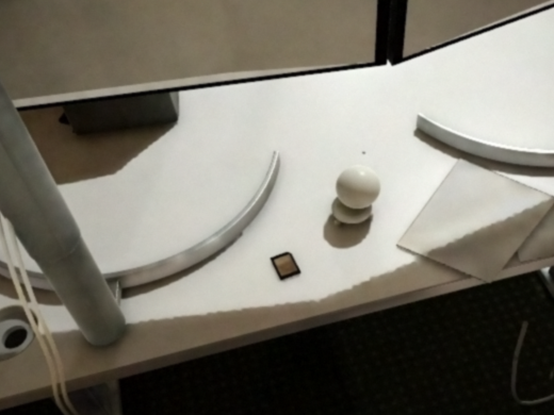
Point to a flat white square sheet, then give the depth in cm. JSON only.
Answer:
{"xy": [499, 215], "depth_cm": 68.0}

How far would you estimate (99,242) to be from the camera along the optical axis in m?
0.716

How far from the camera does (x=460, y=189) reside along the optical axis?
0.711 meters

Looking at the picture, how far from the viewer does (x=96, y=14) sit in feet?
1.550

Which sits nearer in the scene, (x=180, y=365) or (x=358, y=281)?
(x=358, y=281)

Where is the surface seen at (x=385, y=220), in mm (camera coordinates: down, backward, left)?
(15, -696, -122)

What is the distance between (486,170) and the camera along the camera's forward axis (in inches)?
28.61

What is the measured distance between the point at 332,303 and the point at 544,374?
0.969 m

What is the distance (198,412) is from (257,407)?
0.135 metres

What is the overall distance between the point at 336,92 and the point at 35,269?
45.2 cm

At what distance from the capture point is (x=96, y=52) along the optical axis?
49.9cm

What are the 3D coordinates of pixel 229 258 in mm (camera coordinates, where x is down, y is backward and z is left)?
(56, -683, 53)

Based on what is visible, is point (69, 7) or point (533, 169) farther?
point (533, 169)

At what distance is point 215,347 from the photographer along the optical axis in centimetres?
61.9

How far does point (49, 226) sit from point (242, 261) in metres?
0.243

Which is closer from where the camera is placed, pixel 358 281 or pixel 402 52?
pixel 402 52

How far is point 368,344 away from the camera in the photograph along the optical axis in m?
1.473

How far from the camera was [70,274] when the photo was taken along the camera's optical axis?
1.747 feet

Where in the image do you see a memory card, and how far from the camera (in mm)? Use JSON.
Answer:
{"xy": [283, 271], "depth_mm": 660}
